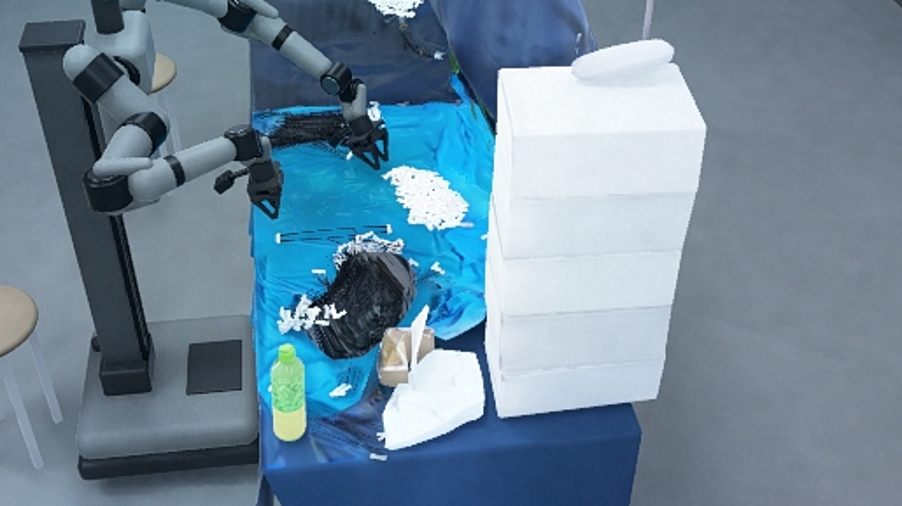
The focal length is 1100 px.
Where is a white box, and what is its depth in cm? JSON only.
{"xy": [596, 139], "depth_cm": 178.5}
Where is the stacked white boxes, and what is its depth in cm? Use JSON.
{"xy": [633, 377], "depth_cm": 214.0}
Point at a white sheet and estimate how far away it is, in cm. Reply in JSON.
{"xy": [410, 407], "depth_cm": 215.2}
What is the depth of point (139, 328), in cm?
287.0
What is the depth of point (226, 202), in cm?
400.2
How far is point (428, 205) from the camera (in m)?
2.694
